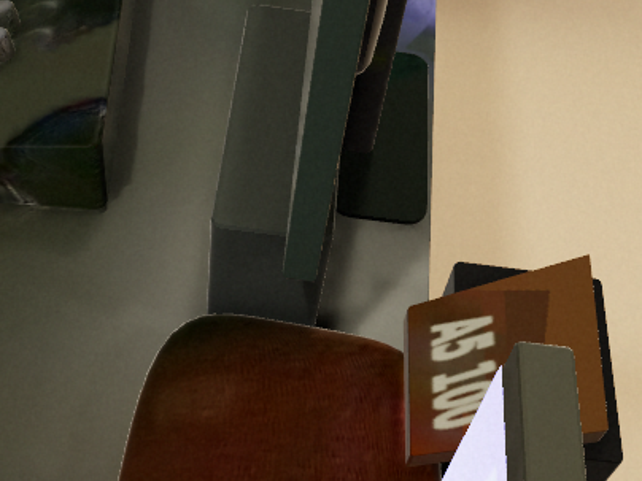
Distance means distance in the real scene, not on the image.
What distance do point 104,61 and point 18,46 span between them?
5.7 cm

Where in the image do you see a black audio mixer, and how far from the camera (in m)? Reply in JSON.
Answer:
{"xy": [46, 75], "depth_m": 0.617}

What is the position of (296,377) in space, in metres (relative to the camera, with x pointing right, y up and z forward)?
(-0.013, -0.070, 0.518)

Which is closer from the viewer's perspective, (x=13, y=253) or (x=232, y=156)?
(x=232, y=156)

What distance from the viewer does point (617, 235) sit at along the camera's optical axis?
1.682 meters

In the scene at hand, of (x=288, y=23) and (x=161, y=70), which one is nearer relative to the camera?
(x=288, y=23)

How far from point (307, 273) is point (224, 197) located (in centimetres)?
6.8

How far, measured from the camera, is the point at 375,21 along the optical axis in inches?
16.41

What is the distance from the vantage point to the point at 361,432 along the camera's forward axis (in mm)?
503

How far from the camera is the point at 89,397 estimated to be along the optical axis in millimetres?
554

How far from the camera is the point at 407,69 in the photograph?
733 mm

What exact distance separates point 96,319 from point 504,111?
1.357 m

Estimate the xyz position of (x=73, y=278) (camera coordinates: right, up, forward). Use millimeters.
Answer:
(-147, -23, 599)

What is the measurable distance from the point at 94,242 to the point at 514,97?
1.358m

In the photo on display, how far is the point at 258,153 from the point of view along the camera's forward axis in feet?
1.725

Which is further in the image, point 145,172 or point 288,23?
point 145,172

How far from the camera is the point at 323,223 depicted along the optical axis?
43.6 centimetres

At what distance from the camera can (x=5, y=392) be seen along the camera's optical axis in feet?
1.805
